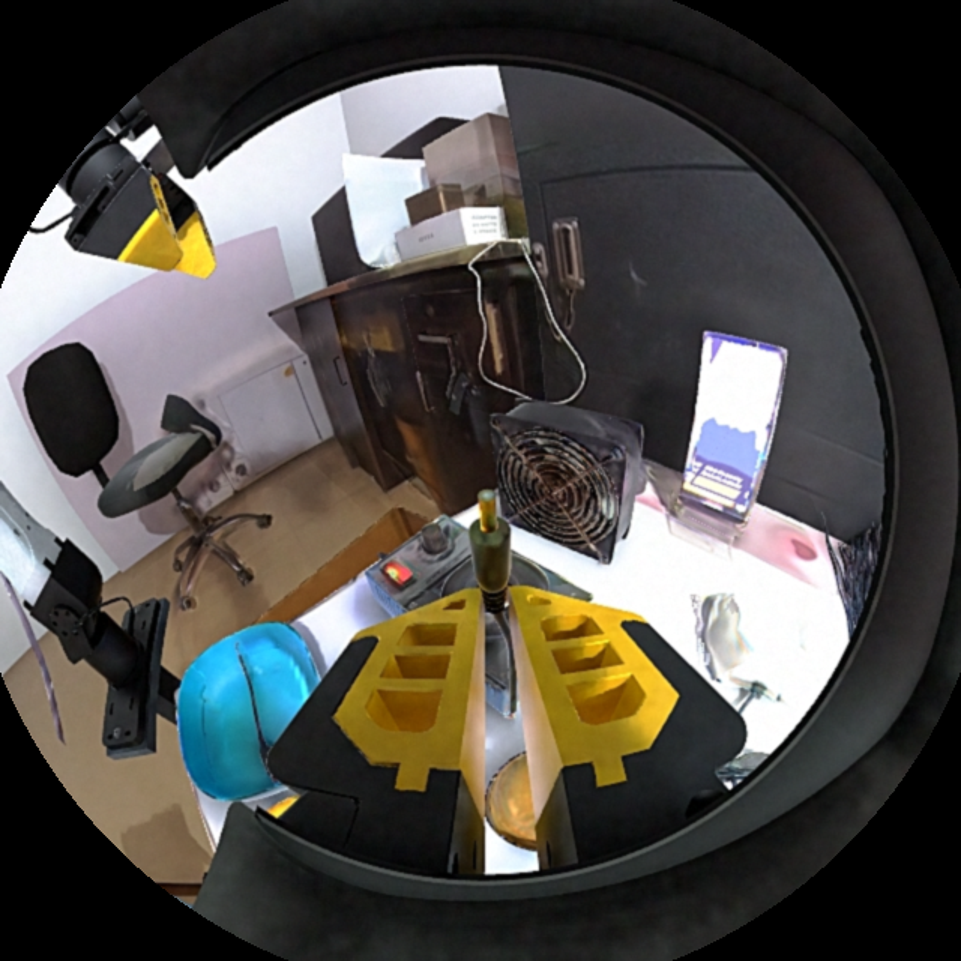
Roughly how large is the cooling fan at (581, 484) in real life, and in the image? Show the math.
Physical size ≈ 12.3 cm
Endpoints: (495, 468), (635, 494)
Size in the image = √((635 − 495)² + (494 − 468)²) = 142 px
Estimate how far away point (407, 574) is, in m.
0.256
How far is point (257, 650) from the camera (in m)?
0.243
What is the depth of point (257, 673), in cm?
23.2
